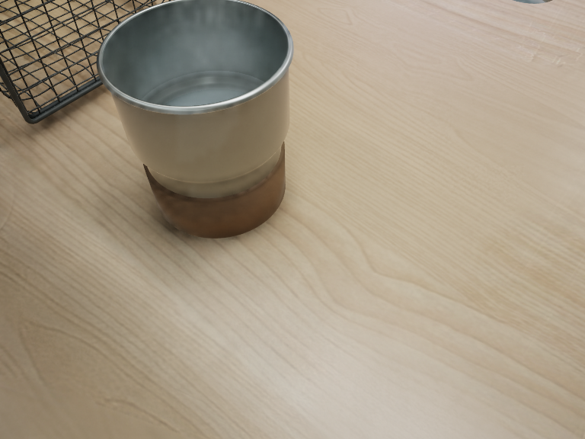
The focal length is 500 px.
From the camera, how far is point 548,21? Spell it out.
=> three hundred fifty-nine millimetres
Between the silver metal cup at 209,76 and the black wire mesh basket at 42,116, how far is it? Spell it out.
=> one hundred eight millimetres
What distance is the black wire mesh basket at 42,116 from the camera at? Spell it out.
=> two hundred eighty-six millimetres
